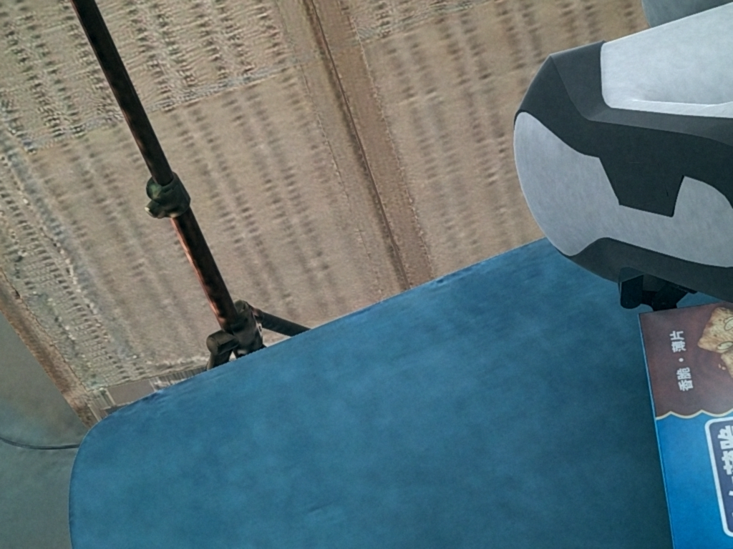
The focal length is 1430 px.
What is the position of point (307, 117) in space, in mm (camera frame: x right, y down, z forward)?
(-65, -174, 1584)

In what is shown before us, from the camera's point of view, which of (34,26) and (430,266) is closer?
(34,26)

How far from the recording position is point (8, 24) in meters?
1.453

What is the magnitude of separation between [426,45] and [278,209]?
0.921 feet

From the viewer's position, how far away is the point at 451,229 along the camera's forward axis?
172.9 cm

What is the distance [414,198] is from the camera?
5.525ft

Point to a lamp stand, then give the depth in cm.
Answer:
(230, 316), 138.7 cm

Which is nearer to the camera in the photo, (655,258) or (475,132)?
(655,258)

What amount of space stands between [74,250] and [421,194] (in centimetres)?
41.7

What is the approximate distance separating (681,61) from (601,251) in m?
0.082

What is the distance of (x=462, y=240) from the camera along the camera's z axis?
5.725ft

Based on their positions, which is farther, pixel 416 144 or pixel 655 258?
pixel 416 144

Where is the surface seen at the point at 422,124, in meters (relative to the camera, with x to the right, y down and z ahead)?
(0.063, -0.168, 1.604)

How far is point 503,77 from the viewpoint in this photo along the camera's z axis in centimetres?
157.0

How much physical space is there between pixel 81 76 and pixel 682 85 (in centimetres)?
105.6

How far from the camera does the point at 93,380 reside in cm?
187.8

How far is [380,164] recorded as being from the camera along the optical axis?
5.361 feet

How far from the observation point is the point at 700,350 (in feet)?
2.613
